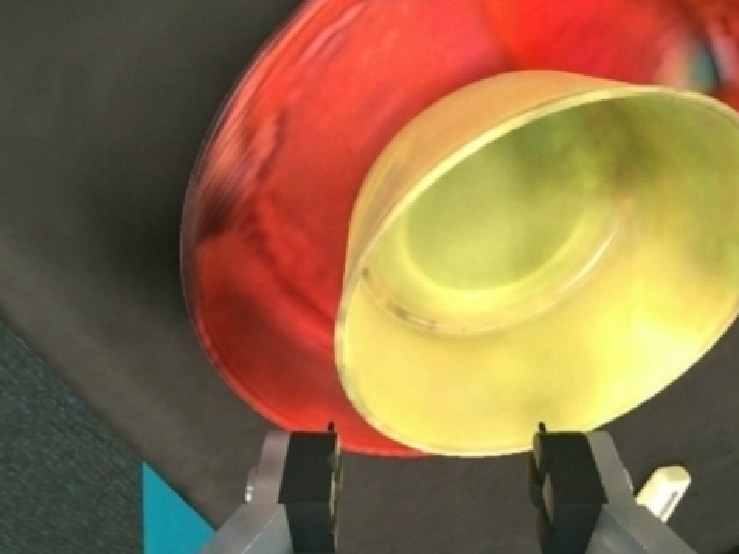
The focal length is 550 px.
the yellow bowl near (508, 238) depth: 0.180 m.
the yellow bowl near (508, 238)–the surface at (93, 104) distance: 0.125 m.
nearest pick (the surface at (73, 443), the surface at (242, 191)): The surface at (242, 191).
